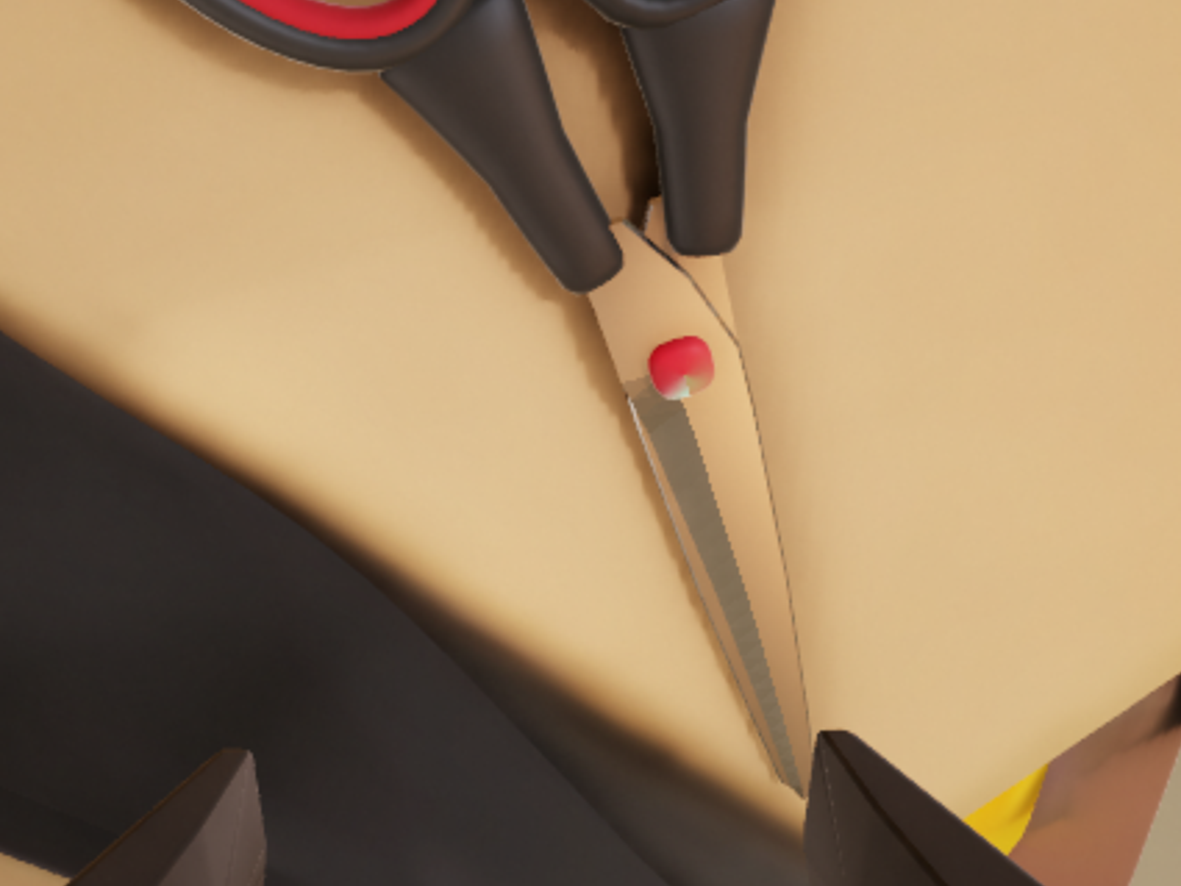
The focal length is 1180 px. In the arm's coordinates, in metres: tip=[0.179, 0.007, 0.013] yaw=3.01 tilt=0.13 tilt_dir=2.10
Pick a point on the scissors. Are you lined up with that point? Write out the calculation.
Scissors: at (490, 51)
Spot straight below the gripper: (482, 344)
Offset right in the picture ≈ 0.002 m
Offset up in the picture ≈ 0.048 m
Picture right, in the arm's axes = (cos(yaw), sin(yaw)) = (cos(3.01), sin(3.01)) = (-0.991, 0.131)
Picture up, in the arm's axes = (-sin(yaw), cos(yaw)) = (-0.131, -0.991)
Move = offset right * picture right + offset up * picture up = 0.002 * (-0.991, 0.131) + 0.048 * (-0.131, -0.991) = (-0.008, -0.047) m
New position = tip + move = (0.179, 0.007) + (-0.008, -0.047) = (0.171, -0.040) m
Length of the move = sqrt((-0.008)^2 + (-0.047)^2) = 0.048 m
Lined up (within 0.02 m)? 0.048 >= 0.02, so no
